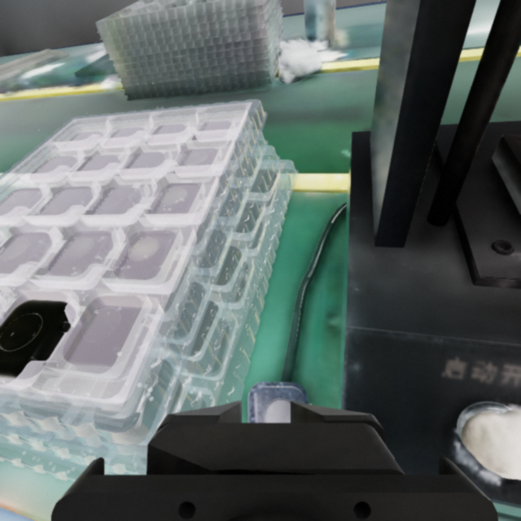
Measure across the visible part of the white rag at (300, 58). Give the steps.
Physical size ~ 8.2 cm
Endpoints: (278, 64), (318, 55)
Apparent size = sqrt((318 - 278)**2 + (64 - 55)**2) = 41 px
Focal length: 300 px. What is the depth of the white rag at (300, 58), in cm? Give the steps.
Distance from the camera = focal length * physical size / apparent size = 300 * 8.2 / 41 = 60.0 cm
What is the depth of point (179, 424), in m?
0.10
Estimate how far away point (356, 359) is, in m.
0.14
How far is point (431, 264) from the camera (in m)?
0.15
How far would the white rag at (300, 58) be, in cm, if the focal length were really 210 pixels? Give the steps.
Distance from the camera = focal length * physical size / apparent size = 210 * 8.2 / 41 = 42.0 cm
